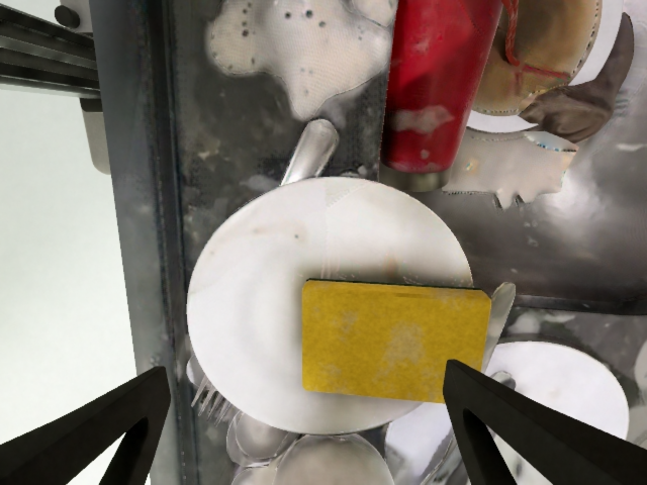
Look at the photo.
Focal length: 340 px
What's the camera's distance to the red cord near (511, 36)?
Close to 28.7 centimeters.
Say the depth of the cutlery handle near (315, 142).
Roughly 20.0 centimeters.
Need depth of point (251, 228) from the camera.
Depth: 20.2 centimeters.
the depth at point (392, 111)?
Estimated at 27.7 centimeters.
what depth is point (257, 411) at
Roughly 23.7 centimeters from the viewpoint.
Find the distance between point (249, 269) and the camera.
Around 21.6 centimeters.
